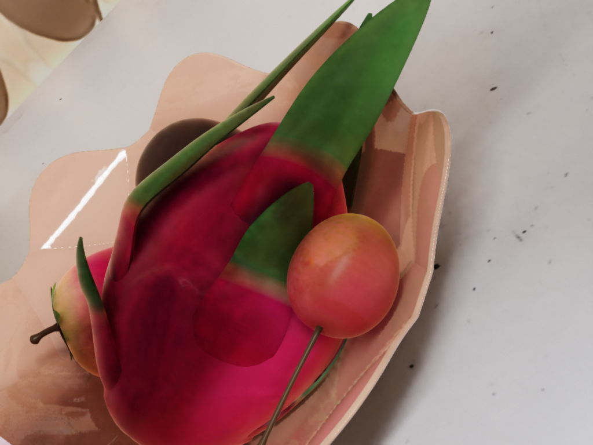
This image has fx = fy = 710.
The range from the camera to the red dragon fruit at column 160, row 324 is 23.1 cm.
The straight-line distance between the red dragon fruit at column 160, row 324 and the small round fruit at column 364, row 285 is 7.0 cm.
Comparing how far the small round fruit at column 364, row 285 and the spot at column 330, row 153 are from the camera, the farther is the spot at column 330, row 153.
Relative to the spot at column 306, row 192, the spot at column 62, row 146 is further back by 31.9 cm.
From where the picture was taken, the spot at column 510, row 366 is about 24.0 cm away.
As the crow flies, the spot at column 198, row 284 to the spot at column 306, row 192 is 4.6 cm.
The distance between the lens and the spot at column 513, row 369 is 23.9 cm.
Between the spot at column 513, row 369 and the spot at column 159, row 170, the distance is 14.0 cm.
